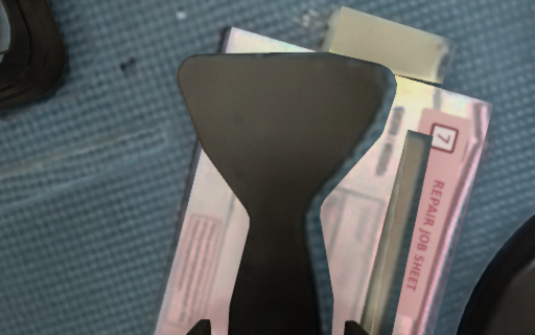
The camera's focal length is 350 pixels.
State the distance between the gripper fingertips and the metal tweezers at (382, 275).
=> 47 millimeters.
